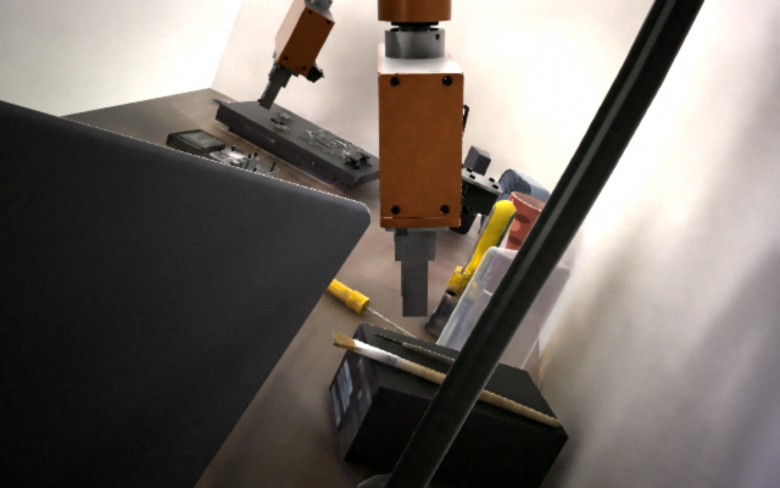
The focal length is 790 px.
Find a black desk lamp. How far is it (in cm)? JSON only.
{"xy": [572, 194], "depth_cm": 21.7}
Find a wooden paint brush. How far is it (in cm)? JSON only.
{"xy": [384, 356], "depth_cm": 54.2}
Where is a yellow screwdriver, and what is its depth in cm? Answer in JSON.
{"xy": [335, 287], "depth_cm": 76.7}
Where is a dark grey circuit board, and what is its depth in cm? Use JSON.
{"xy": [322, 136], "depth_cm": 122.2}
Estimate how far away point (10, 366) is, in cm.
25.2
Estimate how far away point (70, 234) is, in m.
0.22
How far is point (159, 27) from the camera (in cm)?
240.0
